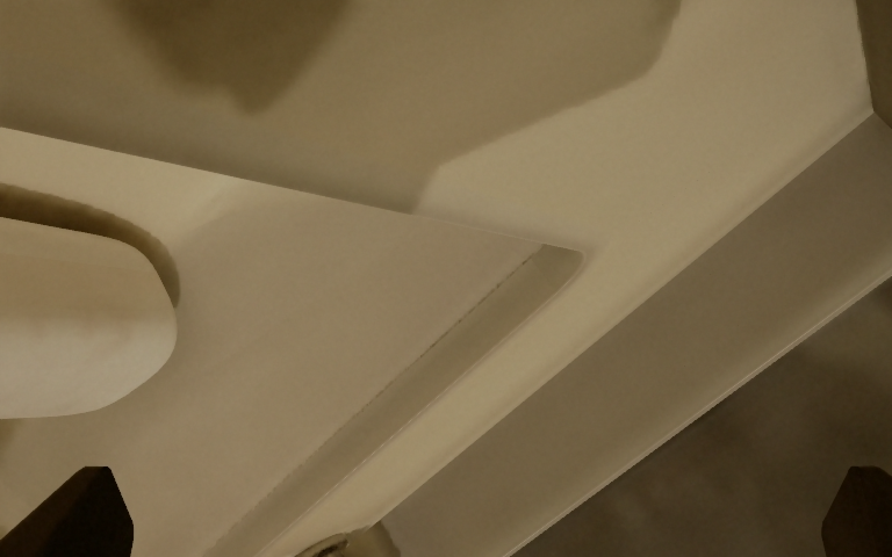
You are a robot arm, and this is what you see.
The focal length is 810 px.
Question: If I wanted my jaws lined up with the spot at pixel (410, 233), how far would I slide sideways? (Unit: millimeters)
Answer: Left 19 mm

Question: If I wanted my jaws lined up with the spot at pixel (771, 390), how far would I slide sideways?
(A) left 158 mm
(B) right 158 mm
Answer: (B) right 158 mm

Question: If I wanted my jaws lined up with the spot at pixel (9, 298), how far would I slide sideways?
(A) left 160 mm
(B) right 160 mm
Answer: (A) left 160 mm

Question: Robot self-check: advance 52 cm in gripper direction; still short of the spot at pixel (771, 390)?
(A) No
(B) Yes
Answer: (A) No

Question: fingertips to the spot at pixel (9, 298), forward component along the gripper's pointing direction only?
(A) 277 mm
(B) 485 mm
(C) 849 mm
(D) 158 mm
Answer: (D) 158 mm

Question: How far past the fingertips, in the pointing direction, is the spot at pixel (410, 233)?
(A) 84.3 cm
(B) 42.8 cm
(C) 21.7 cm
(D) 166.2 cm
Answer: (C) 21.7 cm

